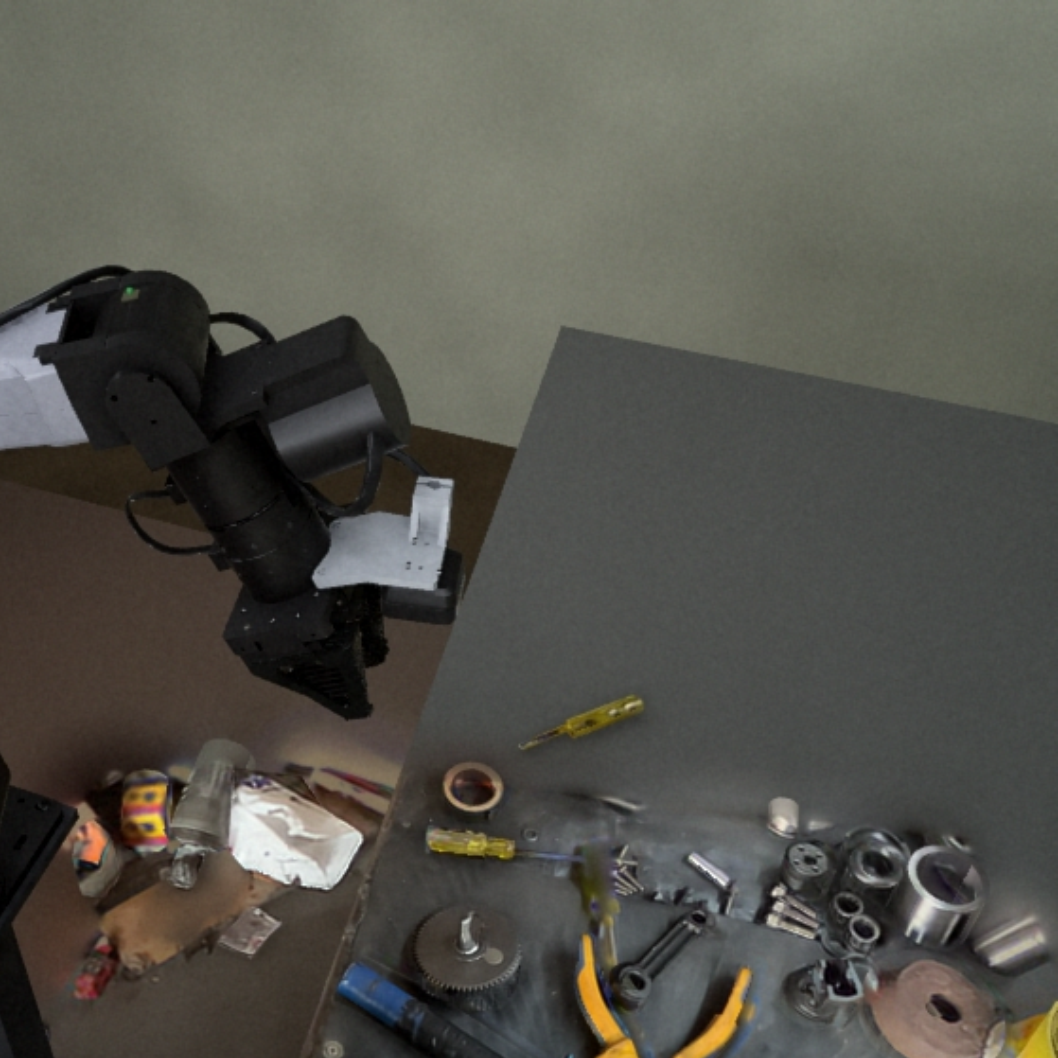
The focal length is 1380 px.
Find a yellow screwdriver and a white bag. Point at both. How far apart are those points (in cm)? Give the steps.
Yellow screwdriver: pixel (581, 722), depth: about 113.5 cm
White bag: pixel (282, 820), depth: about 224.9 cm
Gap across the image: about 41.6 cm
Depth gap = 224.9 - 113.5 = 111.4 cm
Total distance = sqrt(gap across the image^2 + depth gap^2) = sqrt(41.6^2 + 111.4^2) = 118.9 cm
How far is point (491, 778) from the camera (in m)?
1.095
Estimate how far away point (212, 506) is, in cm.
72.7
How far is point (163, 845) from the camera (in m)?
2.299
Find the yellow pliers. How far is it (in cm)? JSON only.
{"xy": [606, 1024], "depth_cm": 93.6}
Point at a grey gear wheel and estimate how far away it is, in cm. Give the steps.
Pixel: (479, 973)
Opposite edges: (410, 957), (522, 957)
Size in pixels = 522 - 410 = 112 px
Actual size: about 7.9 cm
Depth = focal length * actual size / size in pixels = 1380 * 7.9 / 112 = 97.3 cm
